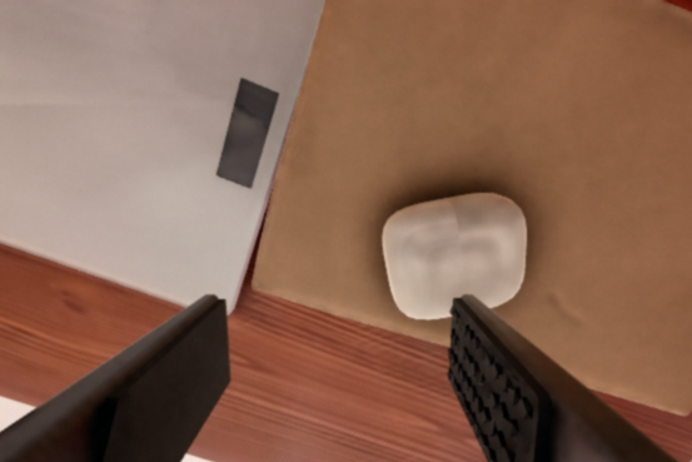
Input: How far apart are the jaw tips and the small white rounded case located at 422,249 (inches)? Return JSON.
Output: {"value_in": 1.7}
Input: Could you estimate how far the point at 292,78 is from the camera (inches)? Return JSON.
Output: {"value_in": 8.5}
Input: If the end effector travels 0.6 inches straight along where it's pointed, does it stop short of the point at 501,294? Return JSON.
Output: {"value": true}
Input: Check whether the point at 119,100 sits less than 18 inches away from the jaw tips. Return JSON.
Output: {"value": true}
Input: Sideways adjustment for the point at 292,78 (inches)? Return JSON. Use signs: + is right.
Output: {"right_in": -1.2}
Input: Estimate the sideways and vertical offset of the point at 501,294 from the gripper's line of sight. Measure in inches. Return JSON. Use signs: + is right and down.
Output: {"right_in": 2.2, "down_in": -0.1}
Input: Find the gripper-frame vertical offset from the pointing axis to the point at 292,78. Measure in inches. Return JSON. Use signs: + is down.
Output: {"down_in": -4.0}
